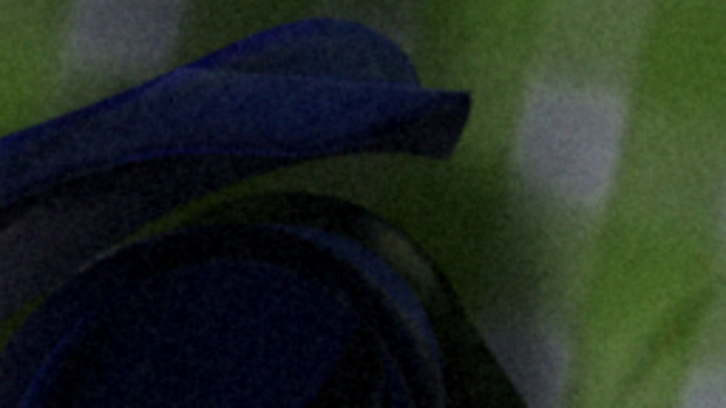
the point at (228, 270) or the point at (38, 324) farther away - The point at (228, 270).
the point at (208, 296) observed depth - 128 mm.
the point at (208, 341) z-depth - 128 mm.
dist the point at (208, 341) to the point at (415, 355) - 61 mm.
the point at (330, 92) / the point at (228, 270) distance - 69 mm.
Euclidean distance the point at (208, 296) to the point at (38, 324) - 42 mm.
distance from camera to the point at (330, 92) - 70 mm.
